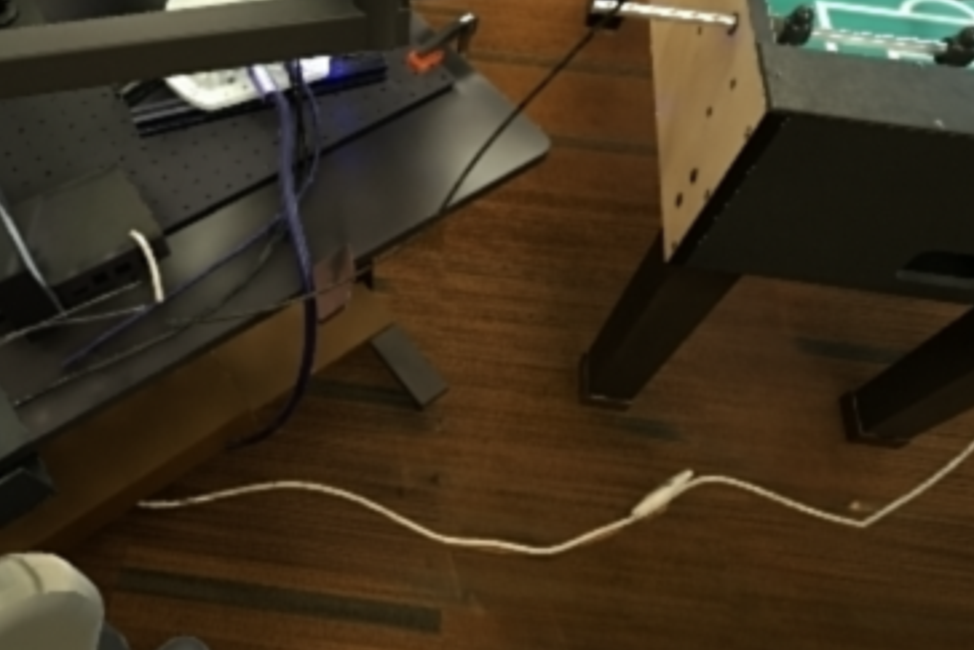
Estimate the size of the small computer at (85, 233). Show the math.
True size ≈ 11.2 cm
Endpoints: (35, 258), (144, 205)
Apparent size = sqrt((144 - 35)^2 + (258 - 205)^2) = 121 px
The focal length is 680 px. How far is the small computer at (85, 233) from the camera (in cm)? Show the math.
Depth = focal length * true size / apparent size = 680 * 11.2 / 121 = 62.9 cm
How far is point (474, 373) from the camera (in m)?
1.523
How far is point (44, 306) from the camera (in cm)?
61.7
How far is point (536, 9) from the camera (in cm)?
216.4
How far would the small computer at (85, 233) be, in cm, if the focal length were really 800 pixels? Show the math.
Depth = focal length * true size / apparent size = 800 * 11.2 / 121 = 74.0 cm
